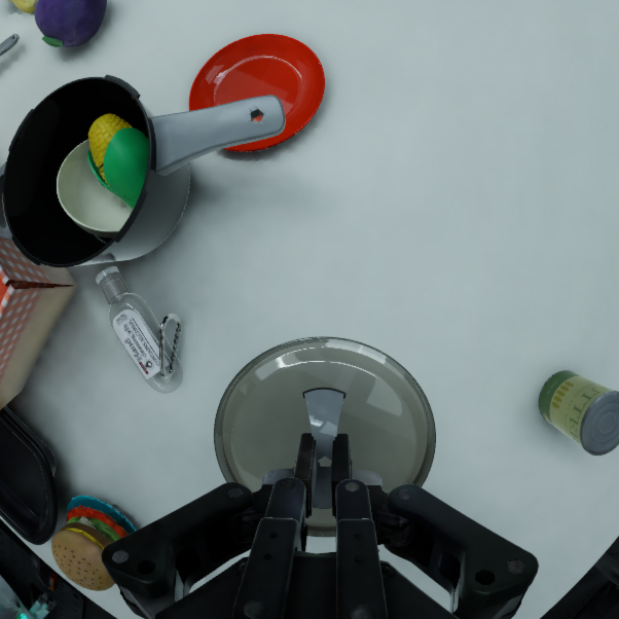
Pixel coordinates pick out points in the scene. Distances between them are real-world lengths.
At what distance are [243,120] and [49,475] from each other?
329mm

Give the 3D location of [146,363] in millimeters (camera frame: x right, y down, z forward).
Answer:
(-117, 39, 251)

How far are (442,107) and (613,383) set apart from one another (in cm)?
25.3

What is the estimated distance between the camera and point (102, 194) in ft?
0.778

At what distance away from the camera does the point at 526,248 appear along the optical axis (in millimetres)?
229

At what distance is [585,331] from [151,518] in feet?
1.286

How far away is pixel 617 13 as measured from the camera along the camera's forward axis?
19.2 cm

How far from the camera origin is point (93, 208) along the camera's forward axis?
0.756 ft

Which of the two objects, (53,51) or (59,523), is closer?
(53,51)

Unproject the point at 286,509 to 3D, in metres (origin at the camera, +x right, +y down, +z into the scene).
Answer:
(-0.009, 0.066, 0.112)

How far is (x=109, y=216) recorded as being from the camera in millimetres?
236

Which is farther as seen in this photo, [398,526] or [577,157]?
[577,157]

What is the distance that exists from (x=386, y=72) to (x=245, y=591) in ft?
0.969

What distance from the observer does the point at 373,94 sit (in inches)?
9.17

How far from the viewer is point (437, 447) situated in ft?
0.813

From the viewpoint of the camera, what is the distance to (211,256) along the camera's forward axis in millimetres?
256

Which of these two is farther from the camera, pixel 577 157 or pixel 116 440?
pixel 116 440
